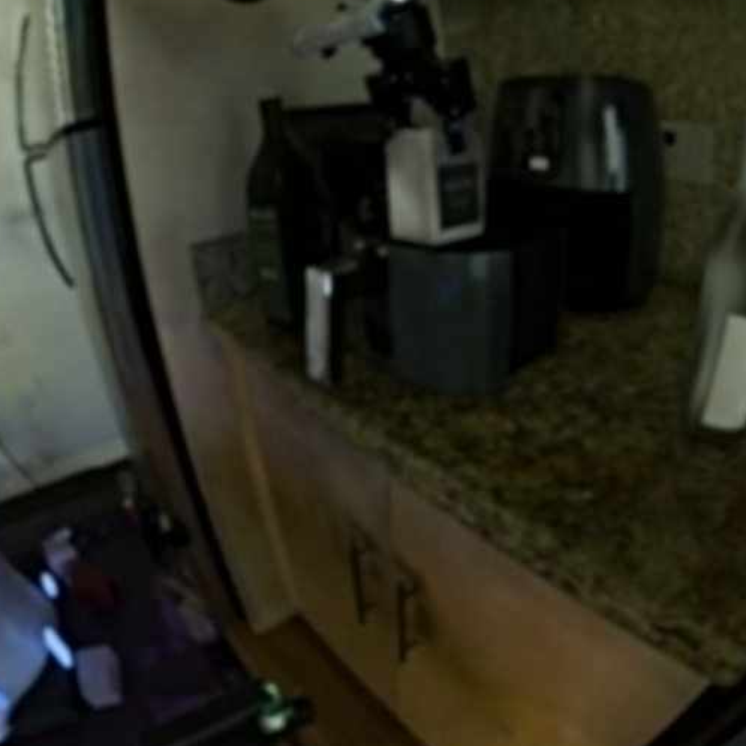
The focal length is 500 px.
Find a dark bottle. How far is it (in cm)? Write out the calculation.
Location: (277, 229)
Opposite edges: (272, 116), (296, 332)
Size in the image = √((296 − 272)² + (332 − 116)²) = 217 px
True size ≈ 27.9 cm
Distance = focal length × true size ÷ size in the image = 500 × 27.9 ÷ 217 = 64.3 cm
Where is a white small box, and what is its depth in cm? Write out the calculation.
Location: (421, 171)
Opposite edges: (432, 128), (438, 244)
Size in the image = √((438 − 432)² + (244 − 128)²) = 116 px
True size ≈ 12.3 cm
Distance = focal length × true size ÷ size in the image = 500 × 12.3 ÷ 116 = 53.0 cm
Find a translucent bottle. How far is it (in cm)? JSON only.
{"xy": [724, 331], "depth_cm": 31.1}
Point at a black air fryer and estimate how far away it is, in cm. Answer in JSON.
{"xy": [555, 138], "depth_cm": 55.5}
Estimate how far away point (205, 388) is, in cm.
83.0
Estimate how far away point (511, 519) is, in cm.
32.3
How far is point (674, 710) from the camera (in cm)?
23.6
